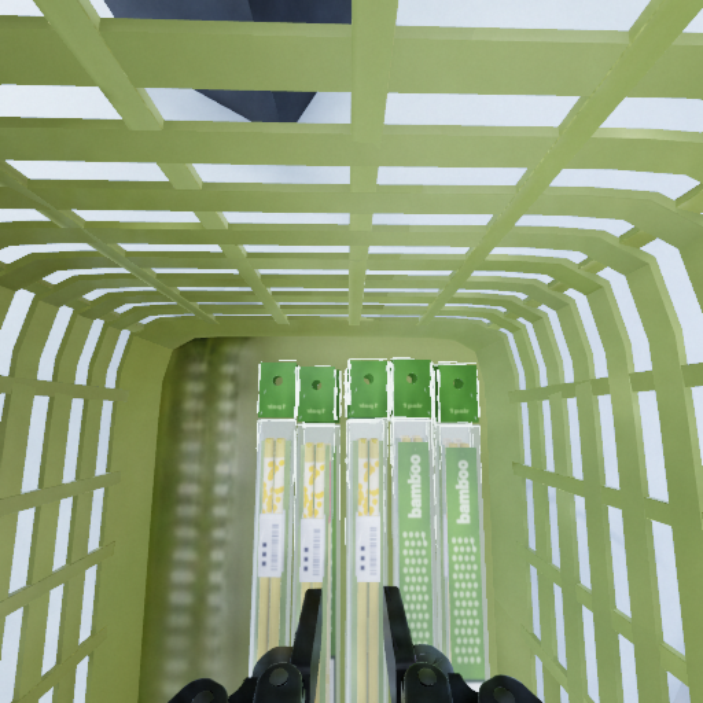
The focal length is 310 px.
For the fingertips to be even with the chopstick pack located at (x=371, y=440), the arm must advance 58 mm.
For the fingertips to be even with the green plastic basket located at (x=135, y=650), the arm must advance 70 mm.
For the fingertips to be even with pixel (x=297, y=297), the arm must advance 11 mm.
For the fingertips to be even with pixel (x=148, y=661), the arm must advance 75 mm.
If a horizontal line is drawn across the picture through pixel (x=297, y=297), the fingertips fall below it.
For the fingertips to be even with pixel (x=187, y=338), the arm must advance 73 mm.
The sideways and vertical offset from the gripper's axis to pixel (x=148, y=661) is 127 mm left and 79 mm down.
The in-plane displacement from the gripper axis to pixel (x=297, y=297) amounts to 27 mm left and 136 mm up.
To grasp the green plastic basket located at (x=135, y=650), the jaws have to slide left.
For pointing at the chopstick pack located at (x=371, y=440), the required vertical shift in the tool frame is up.
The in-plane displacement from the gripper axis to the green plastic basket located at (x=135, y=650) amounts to 133 mm left and 69 mm down.
